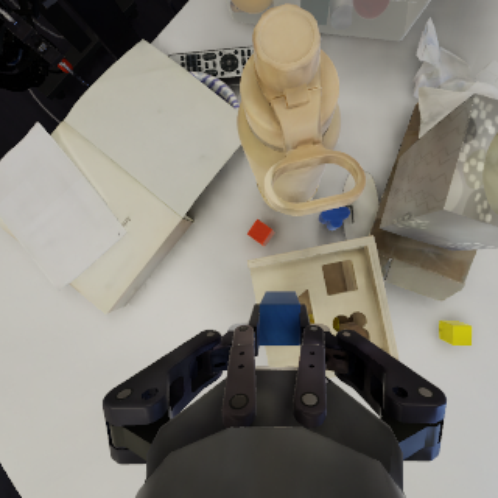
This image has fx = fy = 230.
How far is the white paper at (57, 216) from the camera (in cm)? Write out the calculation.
Real span ≈ 21.6 cm
Endpoints: (7, 154), (94, 262)
Apparent span = √((94 - 7)² + (262 - 154)²) = 139 px
Distance from the camera = focal length · real span / apparent span = 230 · 21.6 / 139 = 35.7 cm
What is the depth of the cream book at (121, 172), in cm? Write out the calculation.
Real span ≈ 24.8 cm
Endpoints: (60, 124), (189, 227)
Apparent span = √((189 - 60)² + (227 - 124)²) = 165 px
Distance from the camera = focal length · real span / apparent span = 230 · 24.8 / 165 = 34.6 cm
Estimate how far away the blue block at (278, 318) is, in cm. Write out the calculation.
Real span ≈ 2.8 cm
Endpoints: (259, 318), (298, 318)
Apparent span = 298 - 259 = 39 px
Distance from the camera = focal length · real span / apparent span = 230 · 2.8 / 39 = 16.5 cm
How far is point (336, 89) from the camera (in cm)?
15.8
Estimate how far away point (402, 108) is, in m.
0.394
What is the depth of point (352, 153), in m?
0.393
